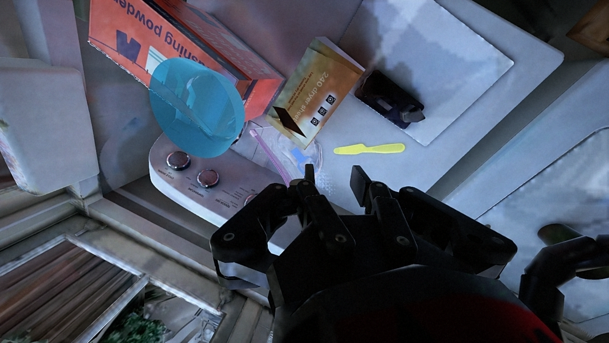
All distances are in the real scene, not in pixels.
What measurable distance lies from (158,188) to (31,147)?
219 millimetres

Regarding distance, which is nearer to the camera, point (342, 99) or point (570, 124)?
point (342, 99)

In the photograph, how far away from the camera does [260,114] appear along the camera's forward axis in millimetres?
453

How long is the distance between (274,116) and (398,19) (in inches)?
11.60

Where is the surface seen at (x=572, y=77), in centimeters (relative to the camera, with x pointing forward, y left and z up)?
(36.2, -52.2, 18.2)

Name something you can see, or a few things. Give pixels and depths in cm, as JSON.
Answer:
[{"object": "black holder", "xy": [400, 112], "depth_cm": 39.2}, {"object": "dryer knob", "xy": [210, 180], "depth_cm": 47.2}, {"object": "yellow utensil", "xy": [345, 150], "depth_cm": 48.3}, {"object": "blue bowl", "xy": [209, 102], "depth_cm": 27.1}, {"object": "orange box", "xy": [315, 70], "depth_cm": 30.6}]

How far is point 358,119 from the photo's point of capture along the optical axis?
17.57 inches

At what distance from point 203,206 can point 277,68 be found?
0.377 metres

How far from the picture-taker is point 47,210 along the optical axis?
0.504 m

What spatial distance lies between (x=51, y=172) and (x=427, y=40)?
0.847 metres

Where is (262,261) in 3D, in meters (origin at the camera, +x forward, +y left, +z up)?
(0.079, 0.018, -0.038)

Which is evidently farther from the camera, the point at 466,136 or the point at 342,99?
the point at 466,136

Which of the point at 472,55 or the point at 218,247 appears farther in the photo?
the point at 472,55

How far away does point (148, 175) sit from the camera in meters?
0.756

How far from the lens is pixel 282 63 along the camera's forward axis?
0.426m

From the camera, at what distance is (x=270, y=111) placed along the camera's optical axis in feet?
1.169

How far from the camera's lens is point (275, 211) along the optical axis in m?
0.123

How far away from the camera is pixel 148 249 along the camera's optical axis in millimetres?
572
